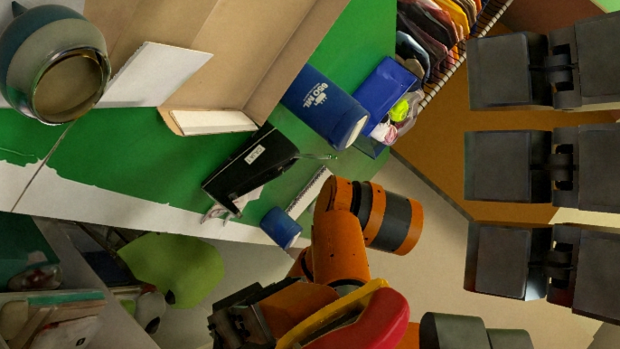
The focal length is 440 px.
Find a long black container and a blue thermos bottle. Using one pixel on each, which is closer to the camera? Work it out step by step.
Long black container: at (277, 149), depth ≈ 76.0 cm
Blue thermos bottle: at (324, 101), depth ≈ 68.7 cm
Compare the depths: 68.7 < 76.0
Closer to the camera: blue thermos bottle
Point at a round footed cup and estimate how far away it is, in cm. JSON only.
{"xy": [60, 49], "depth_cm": 23.7}
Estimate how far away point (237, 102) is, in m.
0.649
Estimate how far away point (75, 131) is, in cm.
41.9
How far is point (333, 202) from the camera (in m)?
0.439
